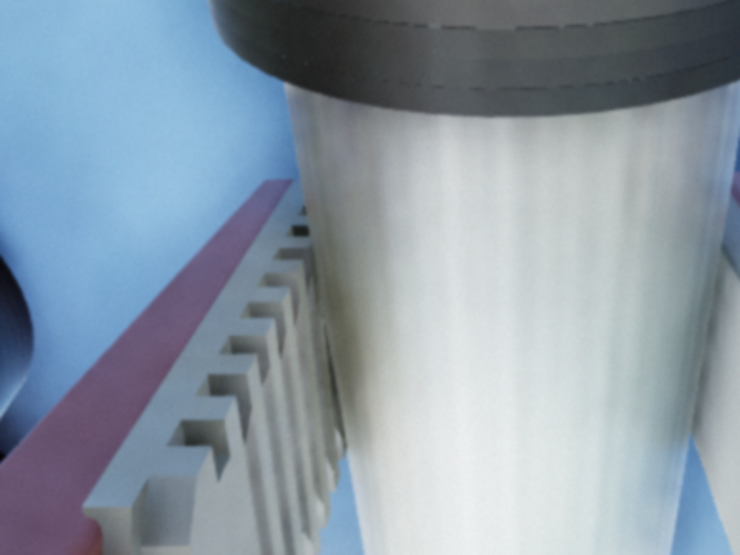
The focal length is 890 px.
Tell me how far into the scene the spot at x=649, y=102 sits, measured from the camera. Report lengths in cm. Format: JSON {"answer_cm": 4}
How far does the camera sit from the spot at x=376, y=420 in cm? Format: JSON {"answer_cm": 6}
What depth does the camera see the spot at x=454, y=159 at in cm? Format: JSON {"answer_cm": 4}
